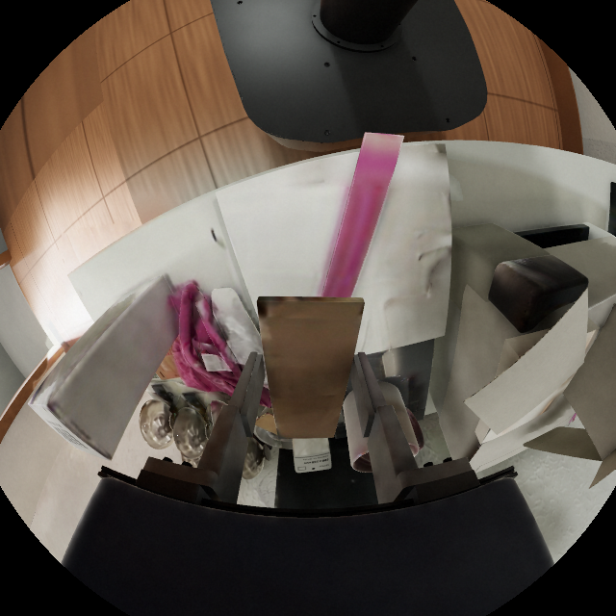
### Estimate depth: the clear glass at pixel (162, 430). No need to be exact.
14 inches

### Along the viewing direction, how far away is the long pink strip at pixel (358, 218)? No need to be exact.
7 inches

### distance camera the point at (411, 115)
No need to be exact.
15 inches

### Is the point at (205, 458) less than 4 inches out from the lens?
yes

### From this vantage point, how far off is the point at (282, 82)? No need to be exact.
13 inches

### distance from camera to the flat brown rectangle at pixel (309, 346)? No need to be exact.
5 inches

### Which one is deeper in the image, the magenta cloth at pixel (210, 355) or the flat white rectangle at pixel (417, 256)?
the magenta cloth

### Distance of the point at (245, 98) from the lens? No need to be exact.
14 inches

